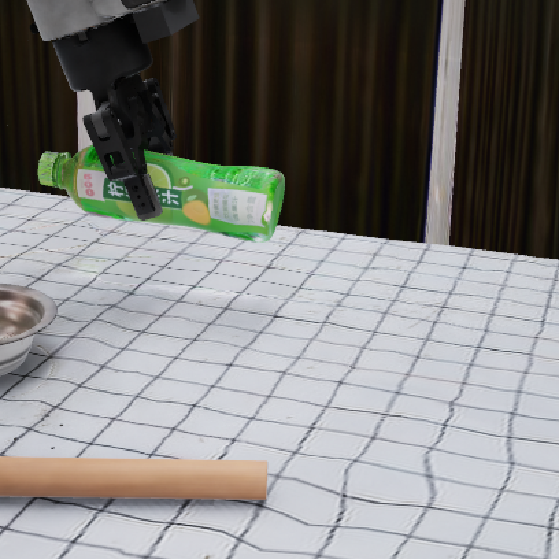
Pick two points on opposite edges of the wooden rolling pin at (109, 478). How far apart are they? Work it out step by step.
Physical size ≈ 2.5 cm
Edges: (109, 457), (109, 497)
Size in the image = 497 - 457 = 40 px
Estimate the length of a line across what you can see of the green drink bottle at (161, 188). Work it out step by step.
Physical size ≈ 19.4 cm
Edges: (61, 172), (280, 208)
Size in the image = √((280 - 61)² + (208 - 172)²) = 222 px
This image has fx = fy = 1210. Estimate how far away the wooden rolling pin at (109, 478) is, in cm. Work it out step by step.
Depth = focal length · physical size / size in the image = 1210 · 2.5 / 40 = 75.6 cm
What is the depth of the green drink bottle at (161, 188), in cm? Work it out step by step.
Depth = focal length · physical size / size in the image = 1210 · 19.4 / 222 = 105.7 cm
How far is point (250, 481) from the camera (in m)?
0.793
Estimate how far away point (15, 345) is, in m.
0.940
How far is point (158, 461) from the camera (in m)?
0.797
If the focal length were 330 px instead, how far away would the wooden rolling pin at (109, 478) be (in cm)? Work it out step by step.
Depth = focal length · physical size / size in the image = 330 · 2.5 / 40 = 20.6 cm
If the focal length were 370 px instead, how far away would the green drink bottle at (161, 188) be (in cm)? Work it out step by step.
Depth = focal length · physical size / size in the image = 370 · 19.4 / 222 = 32.3 cm
